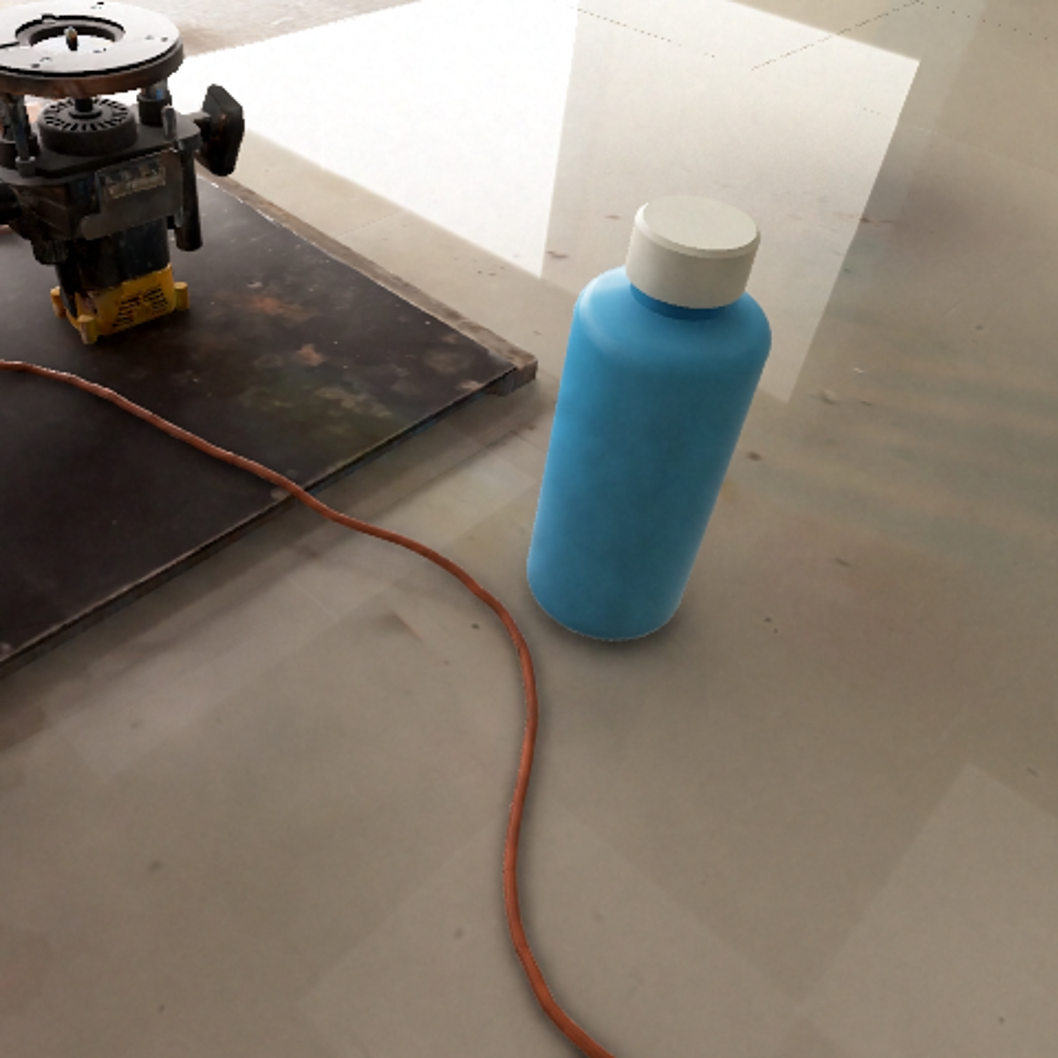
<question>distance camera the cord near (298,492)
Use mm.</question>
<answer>722</answer>
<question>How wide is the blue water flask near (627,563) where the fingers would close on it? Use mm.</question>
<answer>107</answer>
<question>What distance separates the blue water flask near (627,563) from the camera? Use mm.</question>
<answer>617</answer>
